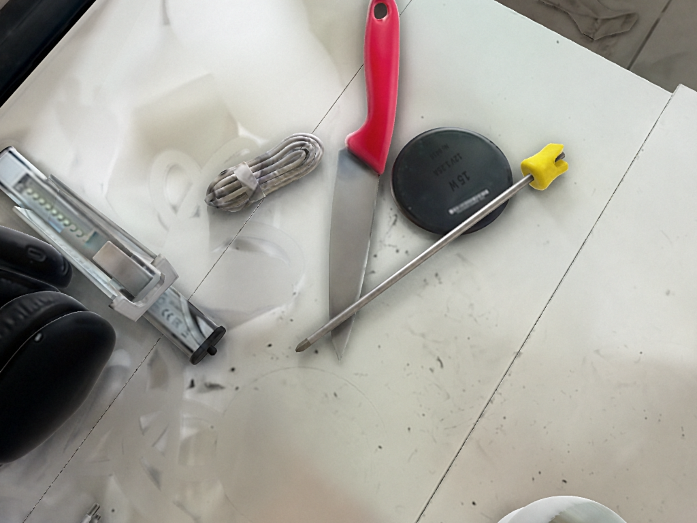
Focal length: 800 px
**Question:** What's the z-distance of the yellow handled screwdriver seen at <540, 167> from the camera?
**Answer:** It's about 21.9 inches away.

**Question:** How far back from the lens is the red handled kitchen knife seen at <364, 168>?
**Answer:** 22.8 inches.

**Question:** Along the camera's depth axis, how much farther is the bundled grey cord seen at <265, 173> than the point at <29, 349>?
**Answer:** 4.0 inches farther.

**Question:** For this image, determine the depth of the light fixture seen at <138, 267>.
**Answer:** 20.5 inches or so.

**Question:** What's the depth to the point at <18, 252>?
**Answer:** Approximately 19.4 inches.

**Question:** Camera-to-point at <298, 159> range?
**Answer:** Depth: 22.4 inches.

